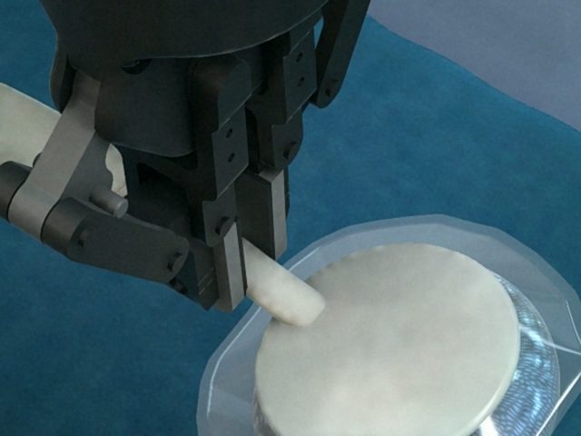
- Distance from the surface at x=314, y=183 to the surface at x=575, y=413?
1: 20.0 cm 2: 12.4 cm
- 2
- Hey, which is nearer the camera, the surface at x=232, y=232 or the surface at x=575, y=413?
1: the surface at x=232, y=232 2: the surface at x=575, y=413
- 1
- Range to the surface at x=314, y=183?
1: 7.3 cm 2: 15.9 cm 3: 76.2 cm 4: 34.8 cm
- 3
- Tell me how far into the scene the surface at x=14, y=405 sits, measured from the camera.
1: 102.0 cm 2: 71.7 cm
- 2
